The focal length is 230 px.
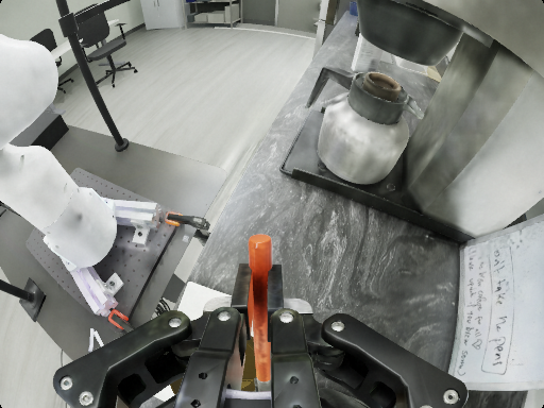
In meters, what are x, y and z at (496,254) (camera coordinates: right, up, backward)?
(0.401, -0.090, -0.271)

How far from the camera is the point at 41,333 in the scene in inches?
32.11

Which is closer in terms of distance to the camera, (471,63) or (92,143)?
(471,63)

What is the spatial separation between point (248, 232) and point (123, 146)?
53.5 cm

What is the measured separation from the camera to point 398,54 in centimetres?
21.6

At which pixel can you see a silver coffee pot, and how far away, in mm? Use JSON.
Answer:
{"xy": [363, 126], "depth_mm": 329}

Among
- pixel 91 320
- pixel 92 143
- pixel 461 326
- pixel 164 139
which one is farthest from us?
pixel 164 139

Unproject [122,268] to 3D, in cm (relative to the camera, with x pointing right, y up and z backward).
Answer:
(-32.3, -13.9, -41.9)

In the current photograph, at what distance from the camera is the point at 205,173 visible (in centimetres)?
58.1

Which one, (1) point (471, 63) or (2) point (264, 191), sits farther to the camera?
(2) point (264, 191)

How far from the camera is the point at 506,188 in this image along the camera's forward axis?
0.734ft

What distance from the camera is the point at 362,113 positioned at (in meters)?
0.324

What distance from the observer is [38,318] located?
32.2 cm

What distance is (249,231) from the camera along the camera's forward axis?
36.8cm

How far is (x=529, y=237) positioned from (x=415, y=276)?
0.232 m

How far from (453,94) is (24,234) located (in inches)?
43.29

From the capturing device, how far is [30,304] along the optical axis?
0.326m

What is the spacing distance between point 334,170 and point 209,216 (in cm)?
105.6
